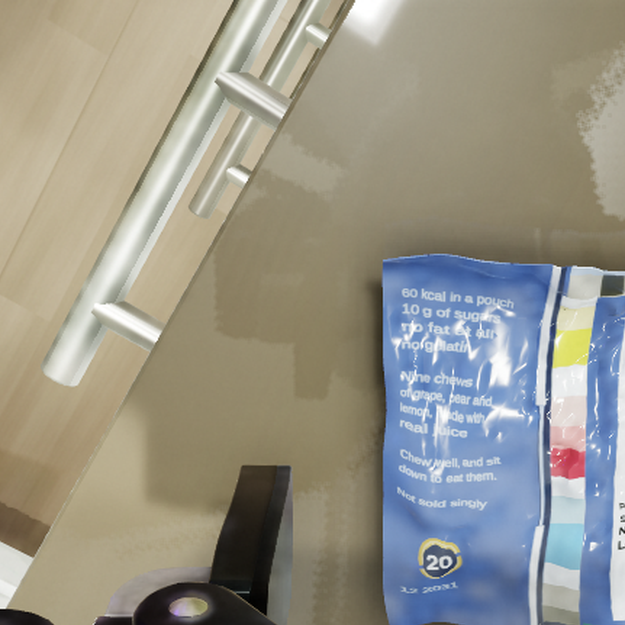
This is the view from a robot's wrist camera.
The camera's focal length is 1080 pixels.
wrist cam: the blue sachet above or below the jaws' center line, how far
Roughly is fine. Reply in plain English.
The end-effector-frame vertical offset from the gripper line to the blue sachet comes out to 1 cm down.
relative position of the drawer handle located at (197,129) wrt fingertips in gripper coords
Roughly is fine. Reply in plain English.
Relative to the jaws and in their own frame, the drawer handle located at (197,129) is 8 cm to the left, 4 cm up and 14 cm forward.
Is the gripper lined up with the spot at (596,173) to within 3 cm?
No.
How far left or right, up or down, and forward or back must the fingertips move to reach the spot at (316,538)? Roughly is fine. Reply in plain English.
Along the gripper's own axes, the spot at (316,538) is offset from the fingertips by 4 cm to the left, 2 cm down and 3 cm forward.
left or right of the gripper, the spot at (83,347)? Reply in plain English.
The spot at (83,347) is positioned to the gripper's left.
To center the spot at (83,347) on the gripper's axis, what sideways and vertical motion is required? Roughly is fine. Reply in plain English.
The in-plane displacement from the gripper axis to the spot at (83,347) amounts to 12 cm to the left and 2 cm down.
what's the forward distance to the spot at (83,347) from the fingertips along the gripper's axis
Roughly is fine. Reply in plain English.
The approach depth from the fingertips to the spot at (83,347) is about 14 cm.
